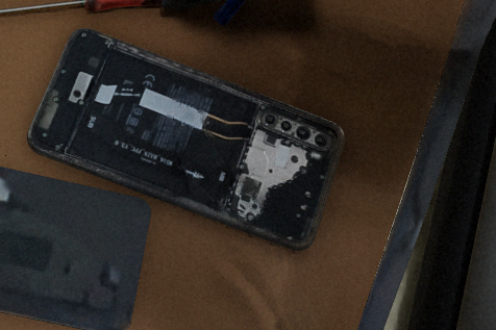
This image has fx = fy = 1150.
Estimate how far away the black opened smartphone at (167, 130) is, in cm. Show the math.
Real span ~ 16.0 cm
Opposite edges: (48, 85), (329, 192)
Apparent span = sqrt((329 - 48)**2 + (192 - 85)**2) = 301 px
Distance from the camera = focal length * real span / apparent span = 1150 * 16.0 / 301 = 61.1 cm
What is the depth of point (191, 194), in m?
0.599
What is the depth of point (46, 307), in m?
0.566
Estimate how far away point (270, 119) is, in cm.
62.4
